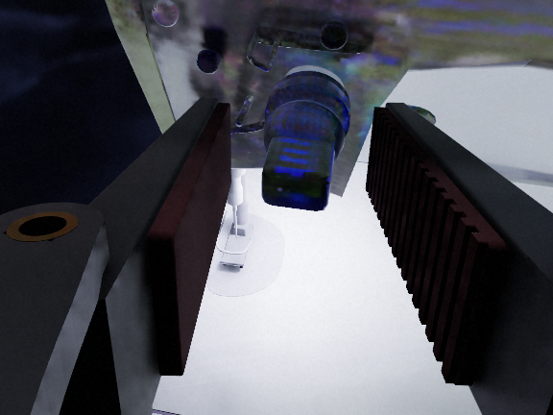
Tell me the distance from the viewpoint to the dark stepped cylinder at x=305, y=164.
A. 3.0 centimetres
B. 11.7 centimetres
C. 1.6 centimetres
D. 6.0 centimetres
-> B. 11.7 centimetres
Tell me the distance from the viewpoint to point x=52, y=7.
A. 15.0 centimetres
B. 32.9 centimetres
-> B. 32.9 centimetres
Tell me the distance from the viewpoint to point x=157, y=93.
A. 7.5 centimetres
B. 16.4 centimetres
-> B. 16.4 centimetres
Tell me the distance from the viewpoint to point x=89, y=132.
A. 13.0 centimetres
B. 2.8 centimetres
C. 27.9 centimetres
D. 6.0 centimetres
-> C. 27.9 centimetres
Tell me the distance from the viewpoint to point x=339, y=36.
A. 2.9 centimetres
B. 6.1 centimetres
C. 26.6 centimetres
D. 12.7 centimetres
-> D. 12.7 centimetres
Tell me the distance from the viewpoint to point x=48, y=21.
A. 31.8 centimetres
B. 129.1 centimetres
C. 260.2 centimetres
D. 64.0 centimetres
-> A. 31.8 centimetres
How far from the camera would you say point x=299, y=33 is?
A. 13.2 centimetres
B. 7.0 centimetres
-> A. 13.2 centimetres
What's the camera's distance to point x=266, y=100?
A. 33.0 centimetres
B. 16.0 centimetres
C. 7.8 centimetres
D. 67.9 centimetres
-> B. 16.0 centimetres
